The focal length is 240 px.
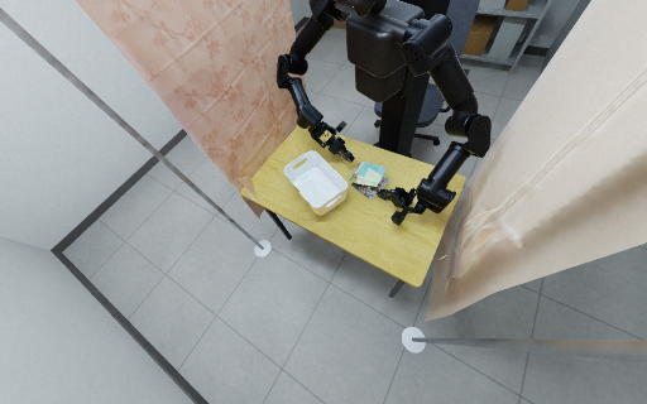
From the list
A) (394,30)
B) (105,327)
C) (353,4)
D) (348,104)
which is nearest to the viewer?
(353,4)

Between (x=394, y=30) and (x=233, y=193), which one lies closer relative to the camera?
(x=394, y=30)

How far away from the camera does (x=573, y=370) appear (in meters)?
1.30

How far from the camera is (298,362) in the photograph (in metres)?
1.49

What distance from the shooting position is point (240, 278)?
71.49 inches

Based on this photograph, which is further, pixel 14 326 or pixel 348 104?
pixel 348 104

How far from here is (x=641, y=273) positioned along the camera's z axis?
1472mm

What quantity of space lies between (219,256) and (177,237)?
1.554 ft

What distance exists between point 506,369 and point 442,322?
370 millimetres

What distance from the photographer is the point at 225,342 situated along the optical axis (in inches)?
63.33

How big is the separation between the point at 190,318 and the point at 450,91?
207.0 cm

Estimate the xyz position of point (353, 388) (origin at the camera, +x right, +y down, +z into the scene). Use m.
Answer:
(0.175, 1.098, 1.392)

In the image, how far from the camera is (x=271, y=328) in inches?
63.44

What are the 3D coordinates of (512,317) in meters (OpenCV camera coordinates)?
(1.162, 0.711, 1.453)

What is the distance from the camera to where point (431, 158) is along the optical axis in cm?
211.4

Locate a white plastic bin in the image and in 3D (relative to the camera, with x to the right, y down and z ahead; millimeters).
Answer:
(308, 182), at (-77, -104, 1257)

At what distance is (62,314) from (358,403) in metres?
1.83

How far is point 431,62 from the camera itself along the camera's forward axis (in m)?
0.71
